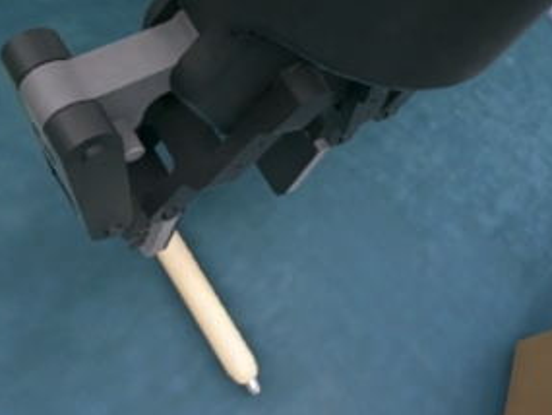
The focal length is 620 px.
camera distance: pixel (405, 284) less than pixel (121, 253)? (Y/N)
N
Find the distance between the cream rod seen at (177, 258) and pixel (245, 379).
0.059m
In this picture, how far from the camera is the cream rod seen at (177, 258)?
0.269m
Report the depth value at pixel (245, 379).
0.259m
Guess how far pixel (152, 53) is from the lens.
0.124m
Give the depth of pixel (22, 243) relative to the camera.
0.263m
